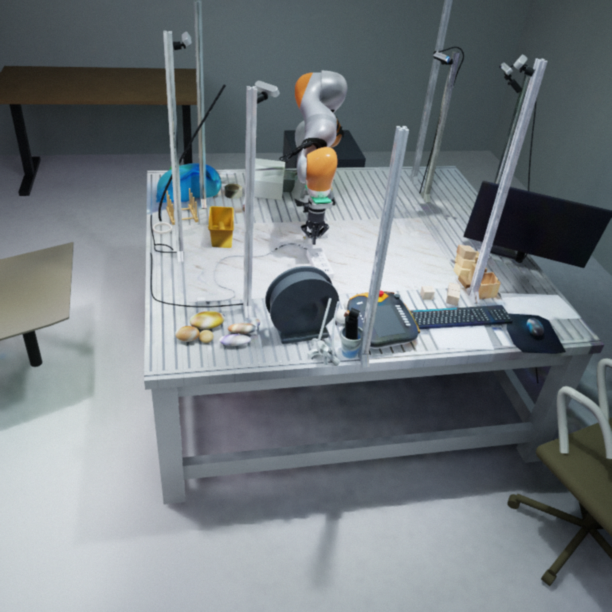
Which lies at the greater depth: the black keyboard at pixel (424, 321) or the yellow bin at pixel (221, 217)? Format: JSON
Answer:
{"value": "yellow bin"}
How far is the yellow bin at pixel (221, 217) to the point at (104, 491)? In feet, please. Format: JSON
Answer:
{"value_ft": 4.4}
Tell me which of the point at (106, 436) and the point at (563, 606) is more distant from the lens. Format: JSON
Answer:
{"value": "point at (106, 436)"}
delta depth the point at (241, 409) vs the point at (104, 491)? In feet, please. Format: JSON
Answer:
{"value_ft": 1.4}
